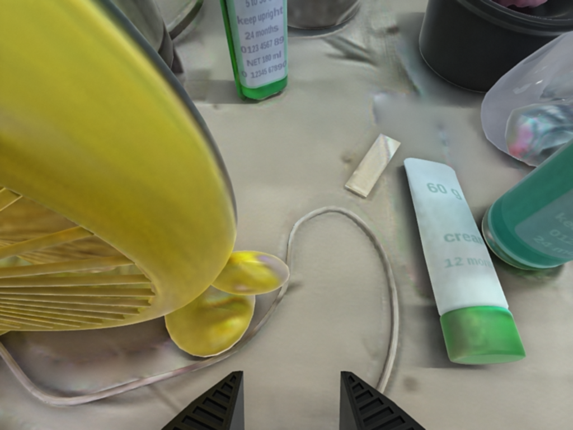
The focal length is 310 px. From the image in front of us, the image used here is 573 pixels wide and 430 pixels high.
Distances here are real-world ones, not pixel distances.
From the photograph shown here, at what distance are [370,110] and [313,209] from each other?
102 millimetres

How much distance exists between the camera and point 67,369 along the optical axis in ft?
0.575

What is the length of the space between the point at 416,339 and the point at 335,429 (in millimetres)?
65

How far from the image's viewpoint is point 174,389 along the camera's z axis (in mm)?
170

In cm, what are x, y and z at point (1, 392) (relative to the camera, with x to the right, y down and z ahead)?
(-15.7, 9.8, 17.1)

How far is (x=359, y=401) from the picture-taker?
0.112m

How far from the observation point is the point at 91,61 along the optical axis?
0.155 ft

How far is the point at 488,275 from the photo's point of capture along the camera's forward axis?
0.160 metres

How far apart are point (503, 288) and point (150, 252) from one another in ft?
0.664

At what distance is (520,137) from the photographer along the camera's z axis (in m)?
0.210

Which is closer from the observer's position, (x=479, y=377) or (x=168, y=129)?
(x=168, y=129)

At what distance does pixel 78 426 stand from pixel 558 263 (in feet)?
0.901

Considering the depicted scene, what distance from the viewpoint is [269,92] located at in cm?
25.4

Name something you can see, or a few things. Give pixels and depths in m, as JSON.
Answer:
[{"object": "grey cord", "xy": [41, 397], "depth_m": 0.161}, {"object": "small beige block", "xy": [374, 161], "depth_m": 0.226}]

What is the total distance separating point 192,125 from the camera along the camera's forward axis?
6.6 centimetres

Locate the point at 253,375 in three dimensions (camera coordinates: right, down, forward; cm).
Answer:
(-1.8, 8.8, 17.2)

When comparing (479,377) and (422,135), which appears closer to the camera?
(479,377)

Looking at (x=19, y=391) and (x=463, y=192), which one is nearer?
(x=19, y=391)
